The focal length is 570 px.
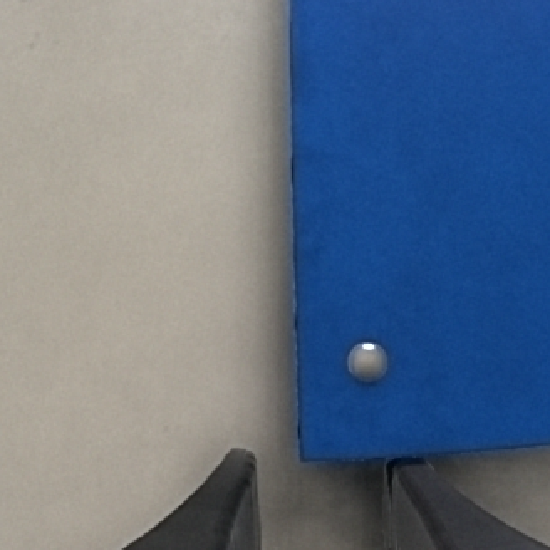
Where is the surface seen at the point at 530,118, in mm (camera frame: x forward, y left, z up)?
(116, -56, 36)

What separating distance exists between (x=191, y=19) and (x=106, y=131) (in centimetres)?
4.1

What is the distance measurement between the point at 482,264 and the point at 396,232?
18mm

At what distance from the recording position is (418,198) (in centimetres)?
11.2

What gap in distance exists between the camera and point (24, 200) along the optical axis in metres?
0.145

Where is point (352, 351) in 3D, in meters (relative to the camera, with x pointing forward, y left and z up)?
(0.105, -0.014, -0.014)

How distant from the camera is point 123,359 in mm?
132

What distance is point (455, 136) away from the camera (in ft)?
0.379

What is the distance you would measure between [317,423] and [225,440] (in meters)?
0.031

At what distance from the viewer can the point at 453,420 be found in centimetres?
10.1

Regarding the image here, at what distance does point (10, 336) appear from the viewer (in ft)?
0.447

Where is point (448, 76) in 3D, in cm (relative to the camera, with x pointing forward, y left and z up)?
(11.9, -3.8, 4.5)

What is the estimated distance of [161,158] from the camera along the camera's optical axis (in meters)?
0.143

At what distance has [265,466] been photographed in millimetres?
122

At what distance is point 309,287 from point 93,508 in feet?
0.243

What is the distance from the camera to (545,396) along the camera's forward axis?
101 millimetres

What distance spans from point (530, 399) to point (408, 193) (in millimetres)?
48
